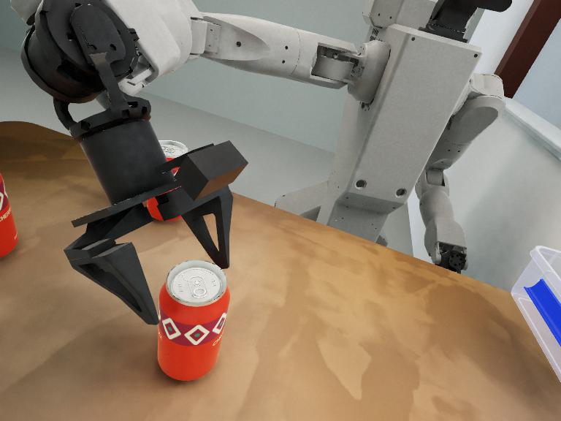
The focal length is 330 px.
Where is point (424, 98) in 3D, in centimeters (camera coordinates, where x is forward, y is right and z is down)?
(79.1, 34.7, -27.0)

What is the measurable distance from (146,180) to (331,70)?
0.704 metres

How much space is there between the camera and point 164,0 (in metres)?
0.449

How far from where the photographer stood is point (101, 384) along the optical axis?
32.4cm

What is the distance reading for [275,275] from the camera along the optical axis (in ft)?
1.638

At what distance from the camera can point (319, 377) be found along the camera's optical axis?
0.380 m

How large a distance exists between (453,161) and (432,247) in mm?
336

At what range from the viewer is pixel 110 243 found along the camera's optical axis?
0.795 ft

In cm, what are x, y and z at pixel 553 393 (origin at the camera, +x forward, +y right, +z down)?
(43.4, 36.1, 24.2)

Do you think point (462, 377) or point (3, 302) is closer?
point (3, 302)

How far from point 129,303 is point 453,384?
395 millimetres

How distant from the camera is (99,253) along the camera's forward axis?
0.235 meters

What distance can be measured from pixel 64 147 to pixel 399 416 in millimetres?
737

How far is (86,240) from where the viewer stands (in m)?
0.259

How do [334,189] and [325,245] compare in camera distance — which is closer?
[325,245]

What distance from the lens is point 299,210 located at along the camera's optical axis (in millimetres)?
1303

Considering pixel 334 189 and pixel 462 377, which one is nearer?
pixel 462 377

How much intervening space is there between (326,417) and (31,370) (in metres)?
0.298

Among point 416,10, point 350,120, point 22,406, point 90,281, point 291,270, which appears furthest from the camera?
point 350,120

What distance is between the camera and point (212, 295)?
0.295 m

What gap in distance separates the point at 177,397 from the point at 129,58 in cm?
31.5

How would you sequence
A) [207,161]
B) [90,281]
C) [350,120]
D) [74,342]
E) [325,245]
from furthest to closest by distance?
1. [350,120]
2. [325,245]
3. [90,281]
4. [74,342]
5. [207,161]

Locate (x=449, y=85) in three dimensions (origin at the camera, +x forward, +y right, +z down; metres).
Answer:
(0.773, 0.398, -0.295)
